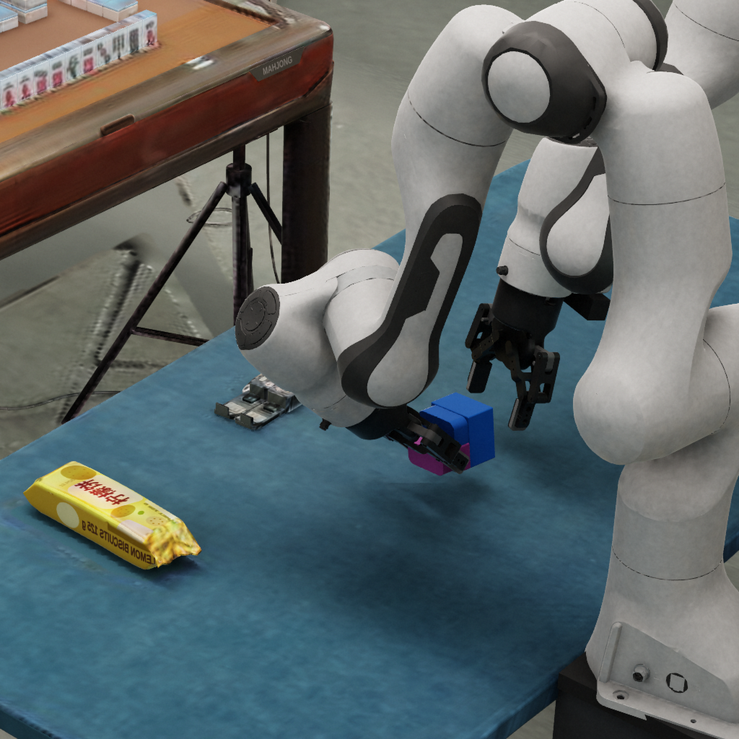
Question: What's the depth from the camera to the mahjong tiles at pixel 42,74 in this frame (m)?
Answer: ~3.85 m

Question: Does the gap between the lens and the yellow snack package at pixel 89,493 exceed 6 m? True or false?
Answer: False

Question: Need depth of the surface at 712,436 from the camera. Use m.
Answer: ~2.57 m

